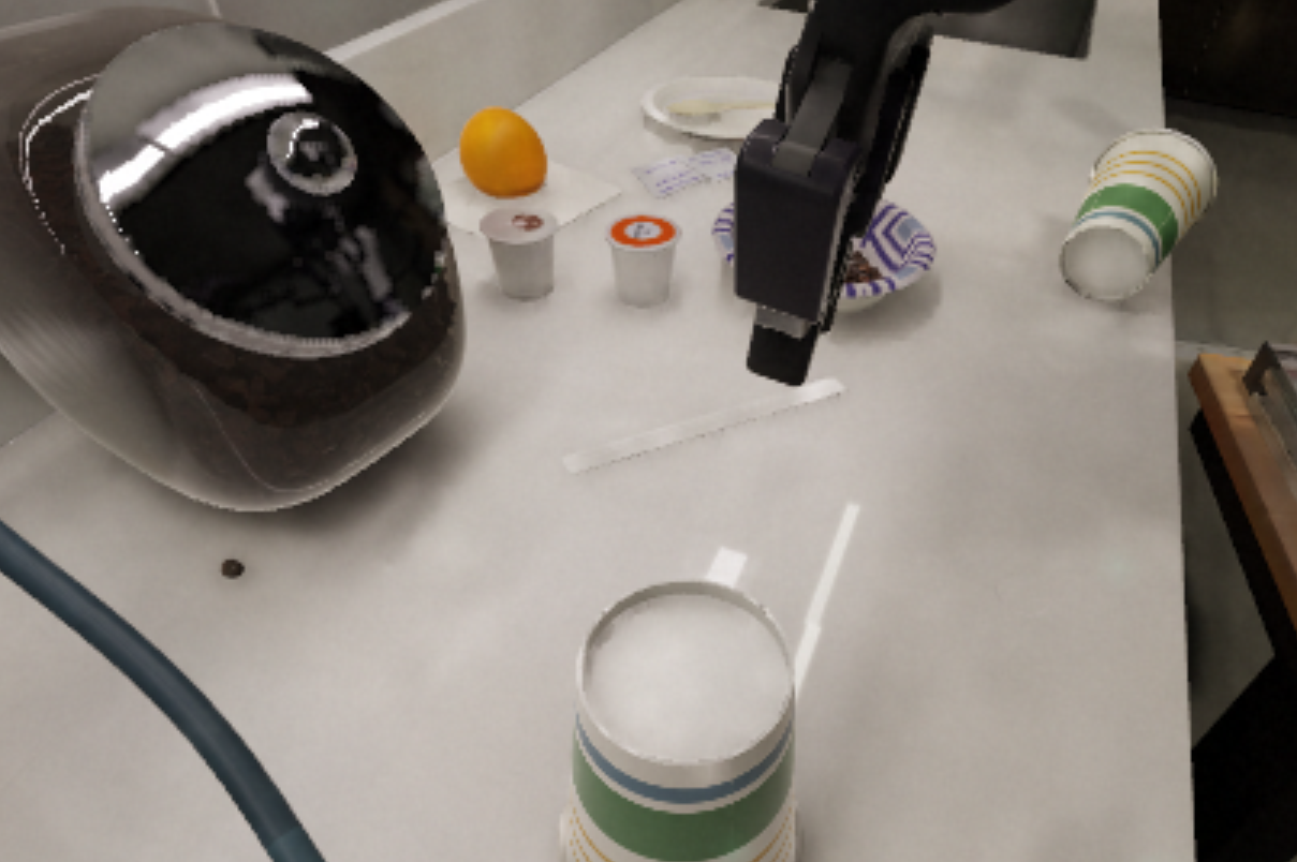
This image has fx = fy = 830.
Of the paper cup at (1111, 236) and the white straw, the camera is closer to the white straw.
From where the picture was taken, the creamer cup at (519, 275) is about 21 in away.
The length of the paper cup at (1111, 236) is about 5 in.
